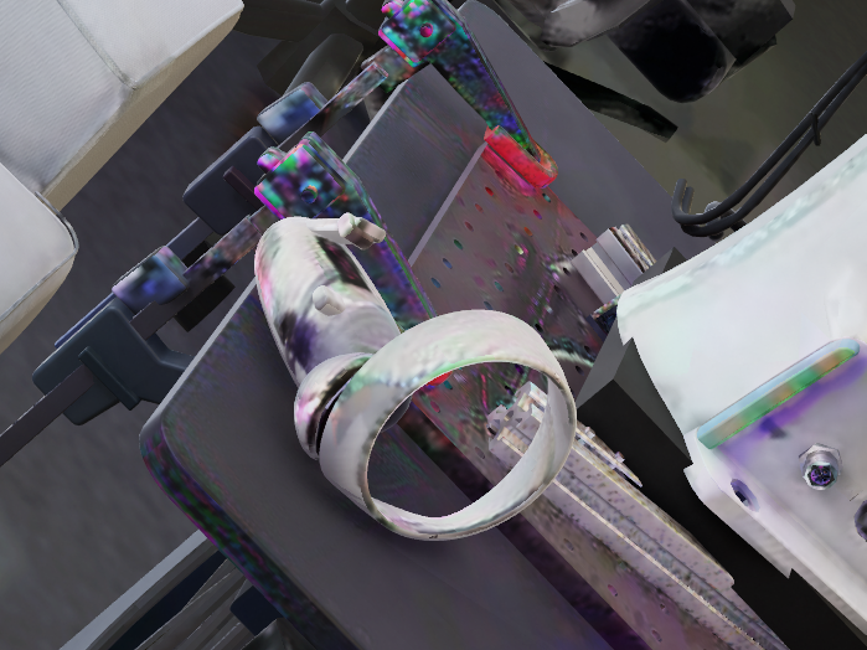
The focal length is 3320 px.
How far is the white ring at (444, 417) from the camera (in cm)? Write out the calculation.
Physical span ≈ 13.1 cm
Opposite edges: (259, 296), (548, 486)
Span in pixels = √((548 − 259)² + (486 − 296)²) = 346 px
Distance = focal length × physical span / span in pixels = 3320 × 13.1 / 346 = 125.7 cm
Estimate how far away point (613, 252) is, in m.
1.504
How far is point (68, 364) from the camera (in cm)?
136.1
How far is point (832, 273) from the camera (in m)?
1.332
